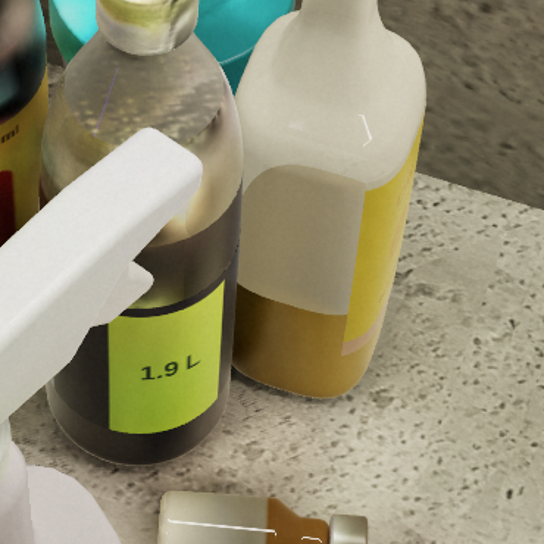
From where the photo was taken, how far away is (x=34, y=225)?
0.723m

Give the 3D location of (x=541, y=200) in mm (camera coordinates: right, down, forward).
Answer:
(105, -28, 1073)

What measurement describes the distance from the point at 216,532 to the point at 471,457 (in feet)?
0.364

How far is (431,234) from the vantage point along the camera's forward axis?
3.505 ft

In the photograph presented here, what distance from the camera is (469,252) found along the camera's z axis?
3.493 feet

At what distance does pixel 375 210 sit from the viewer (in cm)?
91.7

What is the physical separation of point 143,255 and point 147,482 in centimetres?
14.1

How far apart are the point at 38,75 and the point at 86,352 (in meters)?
0.097

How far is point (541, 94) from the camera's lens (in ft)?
3.348

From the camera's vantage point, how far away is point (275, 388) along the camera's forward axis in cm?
102.6

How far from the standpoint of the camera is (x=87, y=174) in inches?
28.99

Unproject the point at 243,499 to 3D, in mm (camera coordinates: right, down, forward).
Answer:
(-10, 79, 967)

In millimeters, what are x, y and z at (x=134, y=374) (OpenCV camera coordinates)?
(-47, 35, 946)

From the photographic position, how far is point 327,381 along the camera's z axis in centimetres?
100.7

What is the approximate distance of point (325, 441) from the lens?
1.014m
